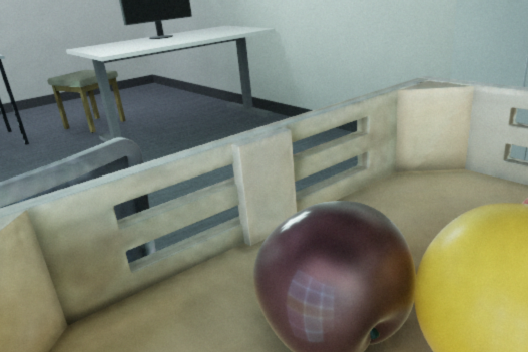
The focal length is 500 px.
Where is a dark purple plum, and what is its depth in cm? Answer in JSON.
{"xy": [324, 281], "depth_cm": 13.9}
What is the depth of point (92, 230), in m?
0.19
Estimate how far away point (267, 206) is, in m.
0.23
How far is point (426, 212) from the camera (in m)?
0.26
